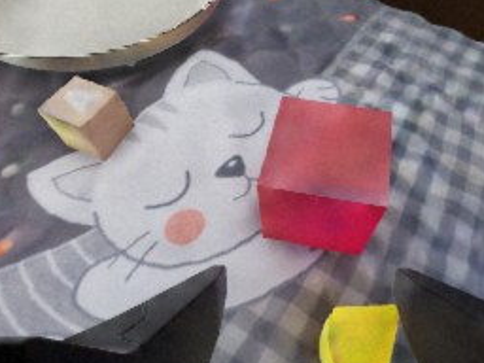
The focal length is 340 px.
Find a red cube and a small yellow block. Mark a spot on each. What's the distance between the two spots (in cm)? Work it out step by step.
Red cube: at (328, 154), depth ≈ 13.5 cm
Small yellow block: at (358, 354), depth ≈ 11.8 cm
Difference across the image ≈ 7.4 cm
Depth difference = 13.5 - 11.8 = 1.7 cm
Straight-line distance = sqrt(difference across the image^2 + depth difference^2) = sqrt(7.4^2 + 1.7^2) = 7.6 cm
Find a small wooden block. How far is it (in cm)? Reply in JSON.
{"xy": [108, 120], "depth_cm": 18.2}
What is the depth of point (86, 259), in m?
0.16
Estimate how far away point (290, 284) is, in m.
0.16
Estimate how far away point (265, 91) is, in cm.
22.2
